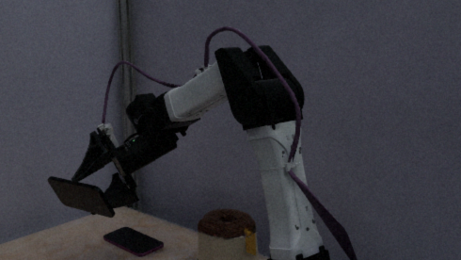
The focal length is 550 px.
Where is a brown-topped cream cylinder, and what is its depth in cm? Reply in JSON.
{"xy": [222, 237], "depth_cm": 102.7}
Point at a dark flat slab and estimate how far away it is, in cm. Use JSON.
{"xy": [92, 203], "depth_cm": 98.2}
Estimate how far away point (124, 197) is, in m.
1.024
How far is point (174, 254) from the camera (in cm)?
119.0
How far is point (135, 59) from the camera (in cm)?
146.9
